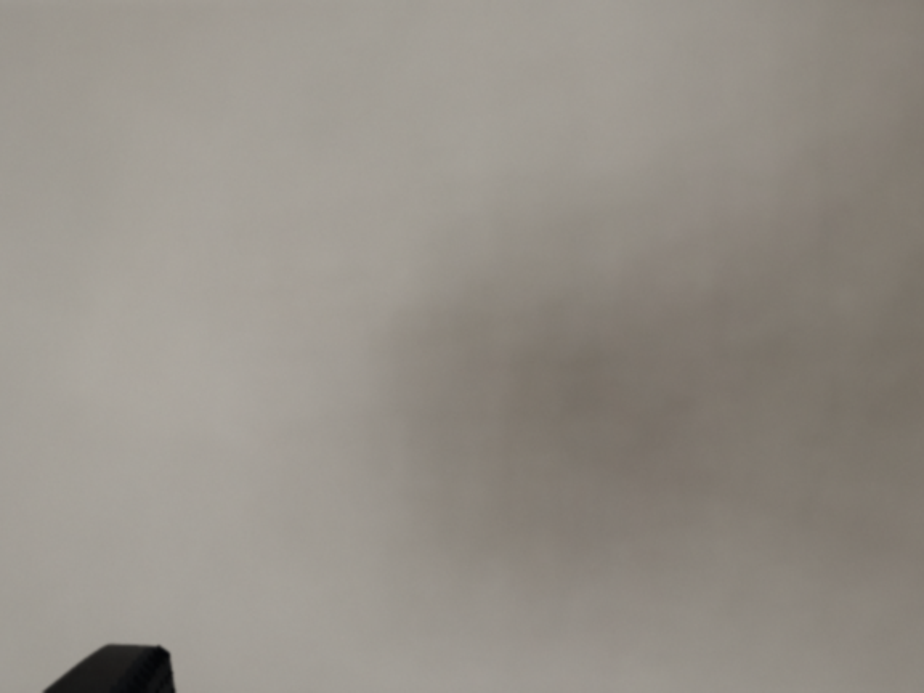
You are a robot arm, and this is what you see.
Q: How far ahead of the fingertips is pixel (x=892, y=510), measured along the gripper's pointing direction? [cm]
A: 8.9 centimeters
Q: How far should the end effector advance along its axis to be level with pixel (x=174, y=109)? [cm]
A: 10.2 centimeters
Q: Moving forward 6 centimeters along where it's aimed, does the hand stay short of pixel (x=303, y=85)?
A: yes
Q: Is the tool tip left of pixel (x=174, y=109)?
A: no
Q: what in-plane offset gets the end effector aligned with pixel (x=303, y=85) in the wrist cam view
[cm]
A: 4.1 centimeters to the left, then 3.6 centimeters up
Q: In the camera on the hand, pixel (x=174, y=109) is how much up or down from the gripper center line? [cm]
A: 3.2 centimeters up
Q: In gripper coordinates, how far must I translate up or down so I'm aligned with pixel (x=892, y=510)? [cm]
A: 2.7 centimeters down
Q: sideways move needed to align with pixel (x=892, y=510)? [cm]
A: 4.9 centimeters to the right
